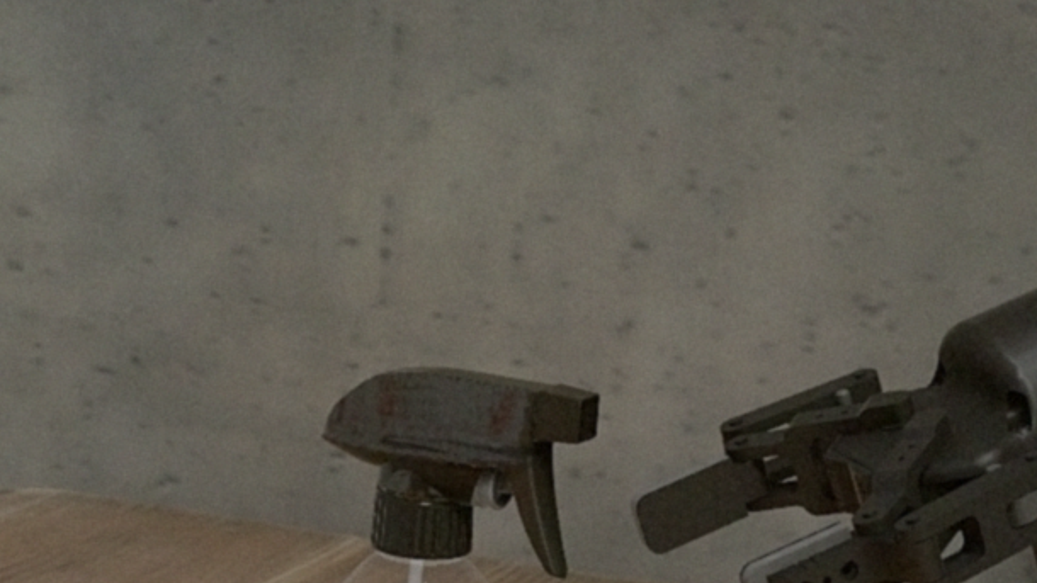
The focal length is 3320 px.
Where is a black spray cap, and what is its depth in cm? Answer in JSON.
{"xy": [425, 447], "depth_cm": 102.4}
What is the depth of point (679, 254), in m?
1.48
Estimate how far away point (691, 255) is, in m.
1.48
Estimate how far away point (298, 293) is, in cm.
154.1
